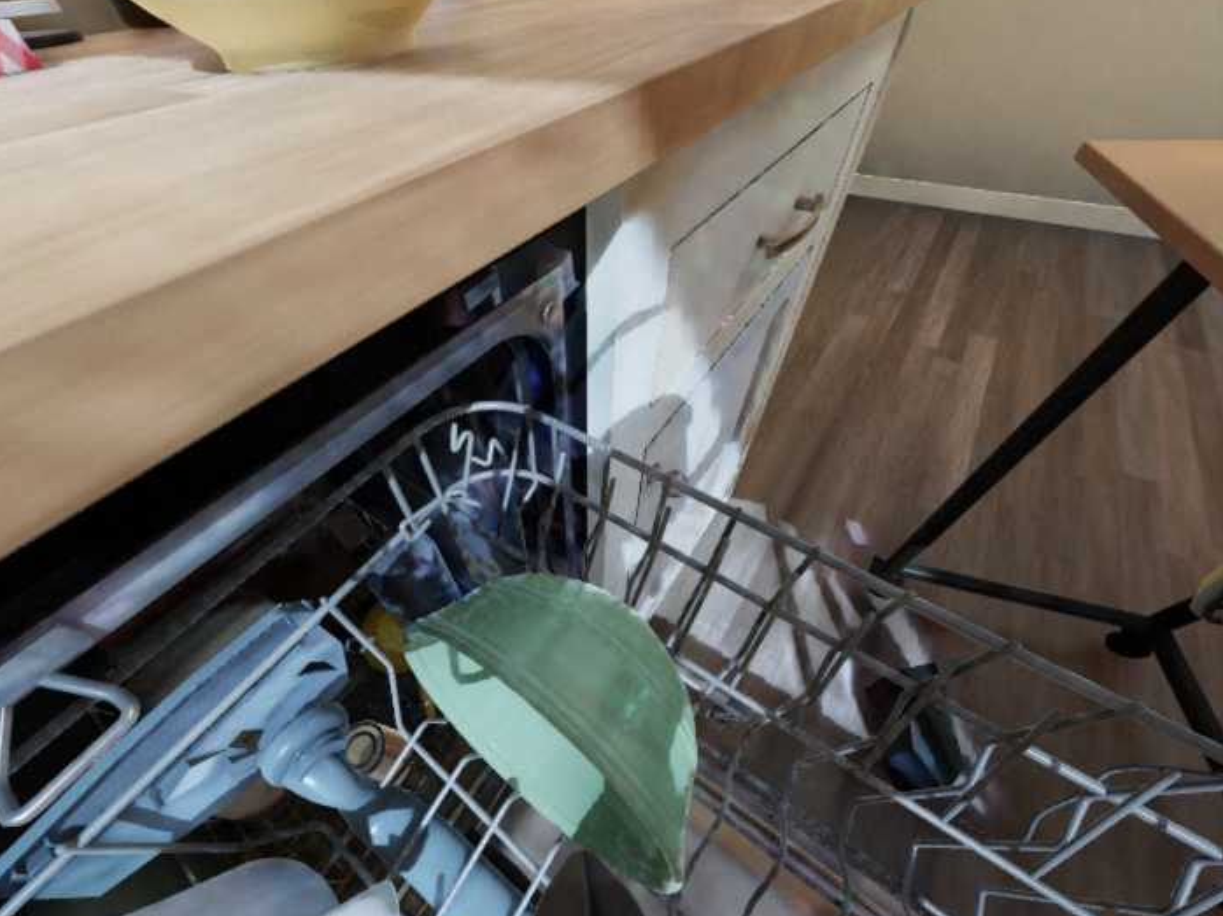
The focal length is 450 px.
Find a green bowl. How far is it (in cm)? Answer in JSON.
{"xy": [598, 694], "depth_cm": 15.7}
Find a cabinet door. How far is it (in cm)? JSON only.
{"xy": [710, 412], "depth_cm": 59.5}
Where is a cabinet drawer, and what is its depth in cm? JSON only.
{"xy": [740, 249], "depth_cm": 36.1}
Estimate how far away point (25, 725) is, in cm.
45.7
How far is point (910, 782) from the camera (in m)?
0.720
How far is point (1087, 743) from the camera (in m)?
0.779
